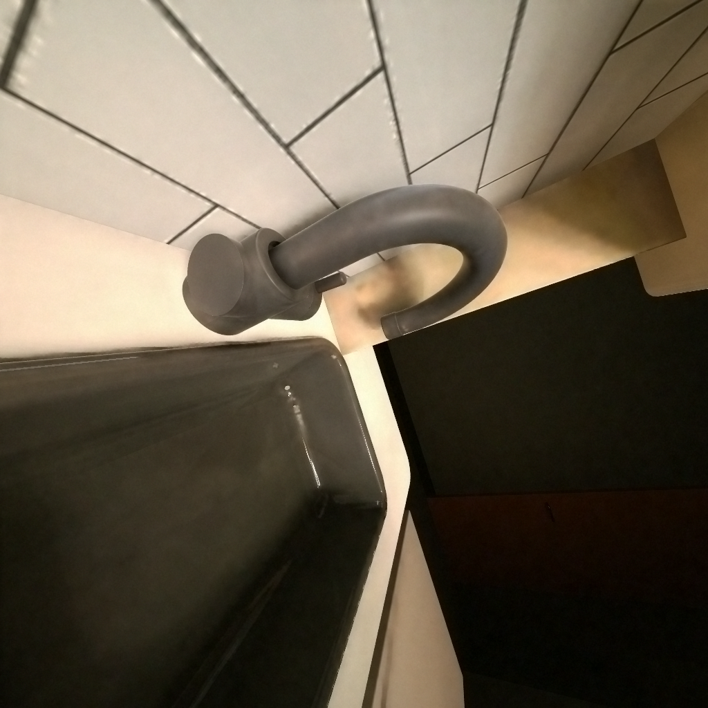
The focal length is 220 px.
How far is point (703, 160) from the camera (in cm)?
12.4
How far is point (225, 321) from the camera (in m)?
0.108
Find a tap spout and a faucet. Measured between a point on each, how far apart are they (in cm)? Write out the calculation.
Tap spout: at (314, 252), depth: about 8.8 cm
Faucet: at (225, 304), depth: about 9.2 cm
Difference in the image plane: about 4.2 cm
Depth difference = 9.2 - 8.8 = 0.4 cm
Total distance = sqrt(difference in the image plane^2 + depth difference^2) = sqrt(4.2^2 + 0.4^2) = 4.2 cm
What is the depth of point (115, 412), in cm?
9.3
